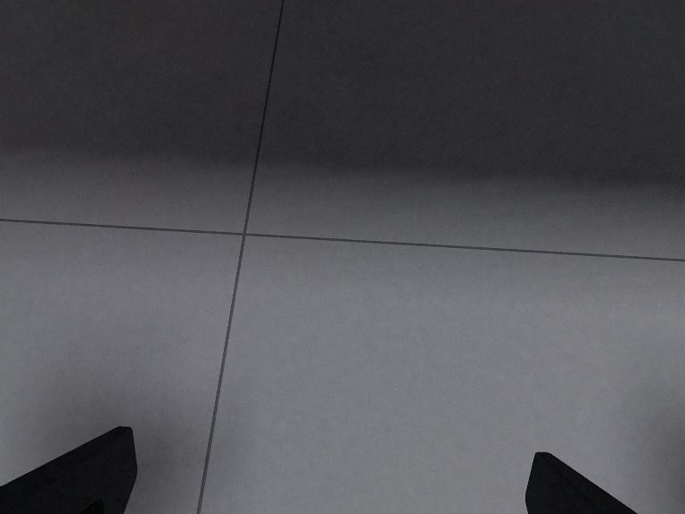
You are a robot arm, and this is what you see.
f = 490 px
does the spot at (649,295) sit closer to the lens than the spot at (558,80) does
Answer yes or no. yes
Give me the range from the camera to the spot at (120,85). about 70.4 centimeters
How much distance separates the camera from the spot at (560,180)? about 64.7 centimeters
